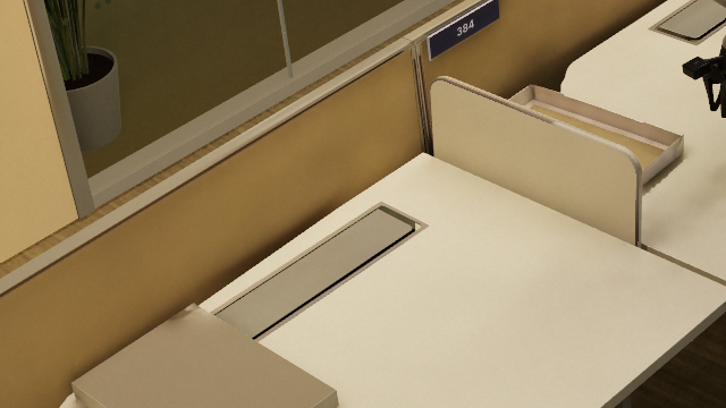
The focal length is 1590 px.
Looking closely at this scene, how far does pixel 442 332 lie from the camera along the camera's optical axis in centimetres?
292.1

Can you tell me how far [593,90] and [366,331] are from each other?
3.108 feet

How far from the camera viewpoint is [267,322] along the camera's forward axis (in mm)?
3004

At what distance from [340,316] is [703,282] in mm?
680

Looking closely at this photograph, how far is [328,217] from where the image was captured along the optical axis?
10.717 feet

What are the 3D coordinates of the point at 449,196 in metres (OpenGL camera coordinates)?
(0.179, 0.015, -3.278)

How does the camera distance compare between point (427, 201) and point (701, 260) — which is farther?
point (427, 201)

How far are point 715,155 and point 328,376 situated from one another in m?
1.00

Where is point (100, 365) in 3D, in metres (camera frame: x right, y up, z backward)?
(-0.478, -0.294, -2.891)

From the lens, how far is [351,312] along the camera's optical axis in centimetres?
300.1

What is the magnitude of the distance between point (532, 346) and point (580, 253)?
0.29m

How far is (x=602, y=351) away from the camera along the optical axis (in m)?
2.83

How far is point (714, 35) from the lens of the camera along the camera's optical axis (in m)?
3.71

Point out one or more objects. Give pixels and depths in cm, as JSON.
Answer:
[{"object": "grey rectangular panel", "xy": [682, 37], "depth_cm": 385.9}]

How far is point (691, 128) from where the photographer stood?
3402 millimetres

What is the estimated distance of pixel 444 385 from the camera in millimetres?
2801

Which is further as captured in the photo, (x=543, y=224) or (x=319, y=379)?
(x=543, y=224)

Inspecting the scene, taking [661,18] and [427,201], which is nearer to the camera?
[427,201]
